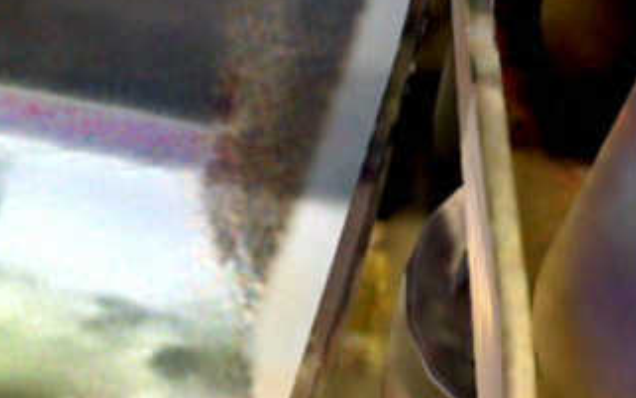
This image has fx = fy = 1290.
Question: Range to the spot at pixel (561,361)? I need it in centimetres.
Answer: 31cm.

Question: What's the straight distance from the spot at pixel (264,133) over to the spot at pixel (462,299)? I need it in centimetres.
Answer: 14cm.

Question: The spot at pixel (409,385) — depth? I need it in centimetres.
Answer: 39cm.

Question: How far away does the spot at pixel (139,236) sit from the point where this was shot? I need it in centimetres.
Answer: 50cm.

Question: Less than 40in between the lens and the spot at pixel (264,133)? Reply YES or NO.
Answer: YES.

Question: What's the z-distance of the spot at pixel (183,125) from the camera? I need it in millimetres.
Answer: 520mm.

